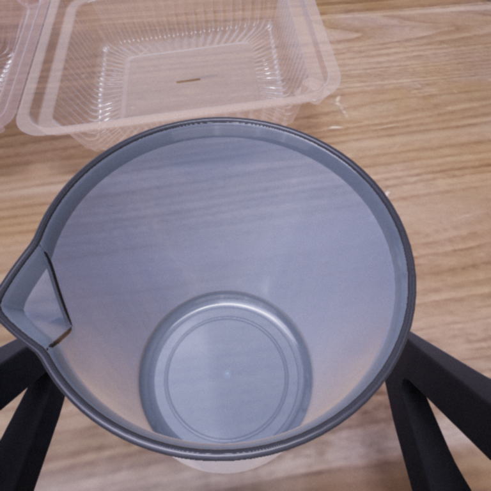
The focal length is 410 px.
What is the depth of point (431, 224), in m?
0.201
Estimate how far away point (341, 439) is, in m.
0.148
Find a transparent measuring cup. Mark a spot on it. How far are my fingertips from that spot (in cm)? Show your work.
Where the fingertips would meet: pixel (230, 338), depth: about 11.7 cm
Transparent measuring cup: pixel (241, 268), depth: about 15.3 cm
Ahead = object depth - fingertip depth = 15.3 - 11.7 = 3.6 cm
Right of the fingertips: about 0.3 cm
Down from the fingertips: about -1.8 cm
Straight-line distance = sqrt(ahead^2 + right^2 + down^2) = sqrt(3.6^2 + 0.3^2 + (-1.8)^2) = 4.0 cm
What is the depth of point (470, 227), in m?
0.201
